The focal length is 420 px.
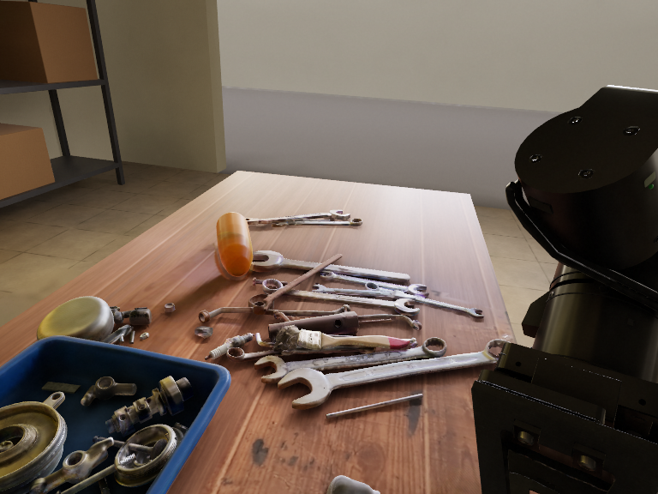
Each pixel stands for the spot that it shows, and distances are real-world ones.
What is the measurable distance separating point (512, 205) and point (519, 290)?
1826 millimetres

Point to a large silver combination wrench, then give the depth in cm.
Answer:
(346, 380), 39.2 cm

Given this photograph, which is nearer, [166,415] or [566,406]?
[566,406]

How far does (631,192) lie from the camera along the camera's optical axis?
17.2 cm

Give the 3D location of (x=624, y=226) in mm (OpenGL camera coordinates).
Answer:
(128, 9, -184)

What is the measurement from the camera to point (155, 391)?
0.341 metres

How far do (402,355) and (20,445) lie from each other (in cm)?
32.1

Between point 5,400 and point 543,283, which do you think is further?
point 543,283

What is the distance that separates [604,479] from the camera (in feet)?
0.515

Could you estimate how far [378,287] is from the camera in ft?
1.806

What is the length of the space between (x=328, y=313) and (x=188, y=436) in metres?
0.219

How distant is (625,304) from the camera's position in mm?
208

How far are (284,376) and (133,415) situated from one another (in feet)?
0.423

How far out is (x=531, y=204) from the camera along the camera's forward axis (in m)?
0.200

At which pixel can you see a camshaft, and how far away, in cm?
(170, 398), 33.6 cm

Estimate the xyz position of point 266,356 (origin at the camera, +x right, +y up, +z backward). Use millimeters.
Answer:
(-61, -107, -416)

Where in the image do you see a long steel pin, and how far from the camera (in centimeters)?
[392,400], 37.7 centimeters

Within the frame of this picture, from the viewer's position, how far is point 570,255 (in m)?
0.207

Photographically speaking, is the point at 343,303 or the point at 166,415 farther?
the point at 343,303

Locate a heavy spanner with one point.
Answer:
(278,260)

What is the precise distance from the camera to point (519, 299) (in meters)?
1.792
